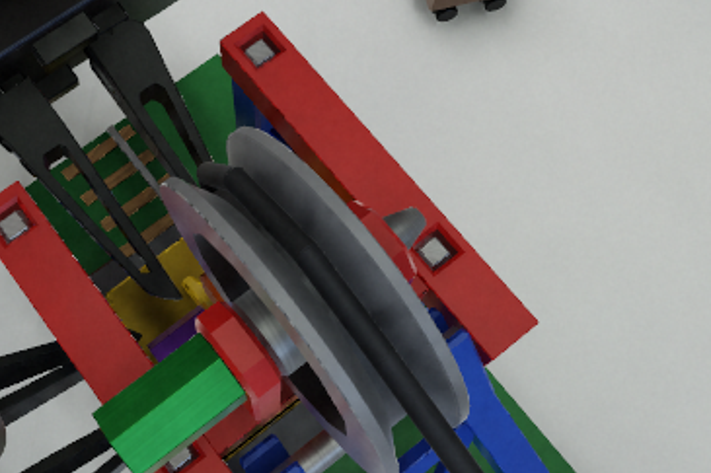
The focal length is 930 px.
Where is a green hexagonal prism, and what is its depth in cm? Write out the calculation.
Position in the image: (166, 423)
Edges: (114, 449), (225, 365)
Apparent size = √((225 − 114)² + (449 − 365)²) = 139 px
Real size ≈ 2.4 cm
Depth = focal length × real size ÷ apparent size = 930 × 2.4 ÷ 139 = 16.1 cm
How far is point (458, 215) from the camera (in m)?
0.40
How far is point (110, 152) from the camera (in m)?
0.36
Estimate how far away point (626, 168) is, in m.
0.41
